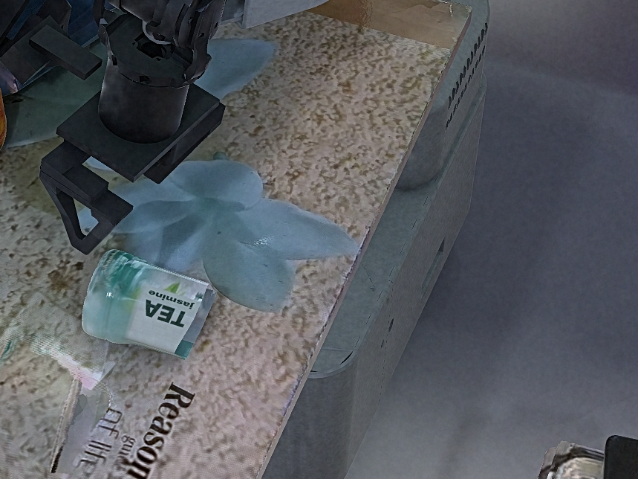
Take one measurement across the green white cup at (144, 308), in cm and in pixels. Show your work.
Real size ≈ 5.9 cm
Opposite edges: (132, 344), (160, 267)
Apparent size = √((160 − 132)² + (344 − 267)²) = 82 px
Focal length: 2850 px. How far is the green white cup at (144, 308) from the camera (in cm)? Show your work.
Depth = focal length × real size / apparent size = 2850 × 5.9 / 82 = 205.1 cm
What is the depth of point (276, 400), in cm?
205.4
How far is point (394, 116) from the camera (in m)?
2.26
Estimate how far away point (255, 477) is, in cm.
200.6
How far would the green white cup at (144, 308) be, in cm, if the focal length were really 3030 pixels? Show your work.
Depth = focal length × real size / apparent size = 3030 × 5.9 / 82 = 218.0 cm
